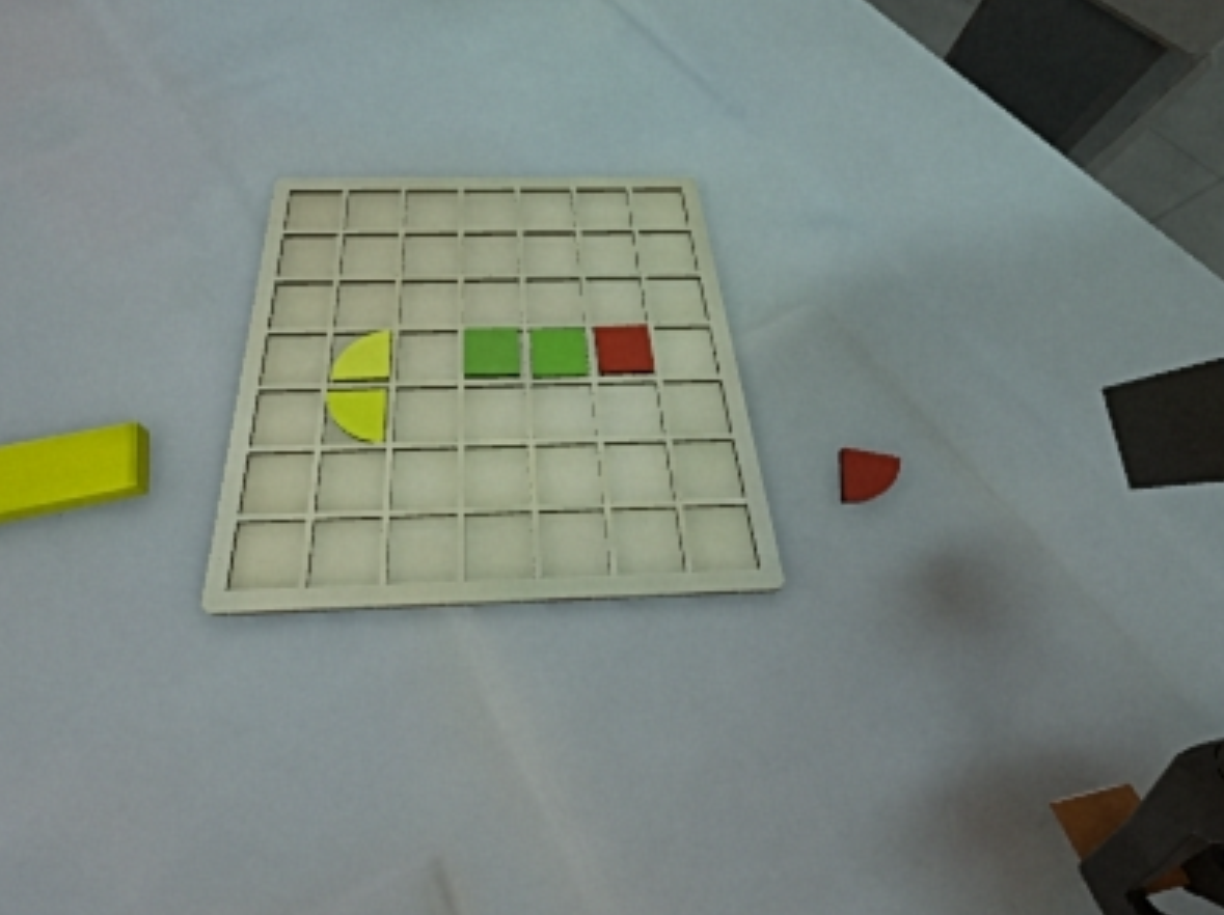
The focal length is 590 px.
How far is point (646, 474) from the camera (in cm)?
24.7
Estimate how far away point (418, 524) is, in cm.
23.5
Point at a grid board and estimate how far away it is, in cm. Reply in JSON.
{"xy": [281, 543], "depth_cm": 23.0}
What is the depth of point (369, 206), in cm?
30.2
